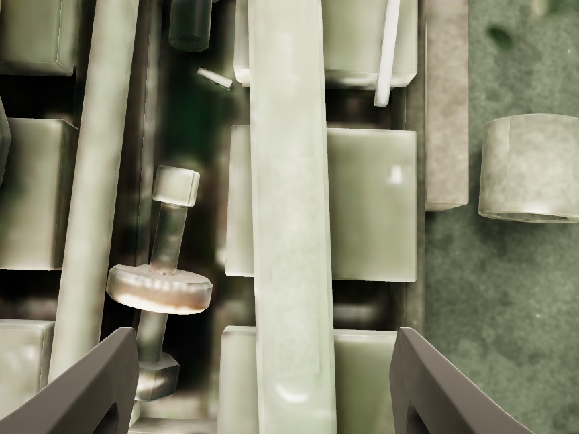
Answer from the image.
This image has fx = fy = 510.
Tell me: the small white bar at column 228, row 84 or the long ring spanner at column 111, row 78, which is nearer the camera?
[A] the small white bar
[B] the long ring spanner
[B]
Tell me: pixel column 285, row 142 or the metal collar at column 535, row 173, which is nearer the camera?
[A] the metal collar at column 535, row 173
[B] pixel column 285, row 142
[B]
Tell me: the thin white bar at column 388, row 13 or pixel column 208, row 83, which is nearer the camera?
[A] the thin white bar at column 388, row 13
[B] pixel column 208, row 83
[A]
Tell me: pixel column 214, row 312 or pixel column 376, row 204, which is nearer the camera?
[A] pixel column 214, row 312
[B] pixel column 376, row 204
[B]
